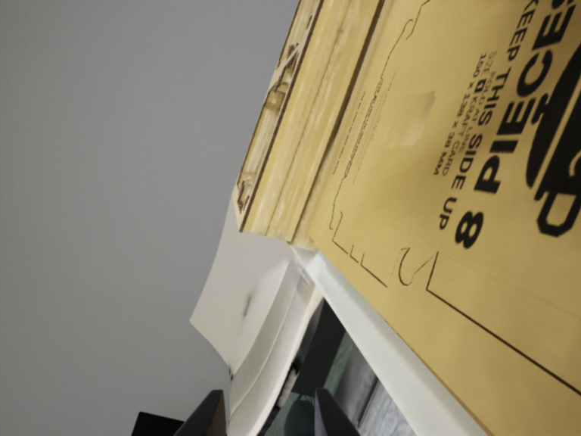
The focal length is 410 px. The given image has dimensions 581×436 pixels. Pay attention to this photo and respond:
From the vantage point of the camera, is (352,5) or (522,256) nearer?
(522,256)

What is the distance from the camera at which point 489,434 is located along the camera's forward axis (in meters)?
0.164

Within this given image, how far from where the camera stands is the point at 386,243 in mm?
290

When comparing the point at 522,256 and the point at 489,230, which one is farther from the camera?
the point at 489,230

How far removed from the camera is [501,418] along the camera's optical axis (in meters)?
0.155

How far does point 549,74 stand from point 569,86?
1.7cm

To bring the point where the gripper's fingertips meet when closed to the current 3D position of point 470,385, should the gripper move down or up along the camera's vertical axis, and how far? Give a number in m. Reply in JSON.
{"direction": "down", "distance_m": 0.021}

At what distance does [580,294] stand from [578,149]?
2.30 inches

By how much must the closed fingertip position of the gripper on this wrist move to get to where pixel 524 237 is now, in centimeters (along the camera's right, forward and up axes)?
(10.4, 6.6, 4.2)

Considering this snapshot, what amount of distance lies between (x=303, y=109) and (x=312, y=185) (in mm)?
93

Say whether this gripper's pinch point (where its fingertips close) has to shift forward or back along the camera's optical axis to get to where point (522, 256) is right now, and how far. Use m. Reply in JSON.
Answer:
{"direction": "forward", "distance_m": 0.064}

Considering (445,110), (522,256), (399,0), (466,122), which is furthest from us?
(399,0)

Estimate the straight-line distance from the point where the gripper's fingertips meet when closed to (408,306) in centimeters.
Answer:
15.0

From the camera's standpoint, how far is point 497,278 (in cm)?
18.0

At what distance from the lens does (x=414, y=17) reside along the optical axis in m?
0.384

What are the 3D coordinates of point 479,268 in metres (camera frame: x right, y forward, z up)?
(0.088, 0.193, -0.024)

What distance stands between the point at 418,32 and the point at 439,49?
0.063 metres

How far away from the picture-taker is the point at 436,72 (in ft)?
0.996

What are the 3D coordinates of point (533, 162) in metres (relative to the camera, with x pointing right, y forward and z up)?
(0.107, 0.182, 0.025)

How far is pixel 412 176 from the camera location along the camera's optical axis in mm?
285

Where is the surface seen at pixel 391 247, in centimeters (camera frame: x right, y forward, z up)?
(7.0, 28.1, -2.0)

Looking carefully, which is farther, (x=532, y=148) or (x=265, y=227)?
(x=265, y=227)

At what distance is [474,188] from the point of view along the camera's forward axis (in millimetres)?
216

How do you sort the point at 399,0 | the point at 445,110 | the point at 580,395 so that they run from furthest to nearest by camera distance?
the point at 399,0 → the point at 445,110 → the point at 580,395

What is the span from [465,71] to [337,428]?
9.78 inches

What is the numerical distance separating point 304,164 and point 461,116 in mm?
264

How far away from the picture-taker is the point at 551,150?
17.5 centimetres
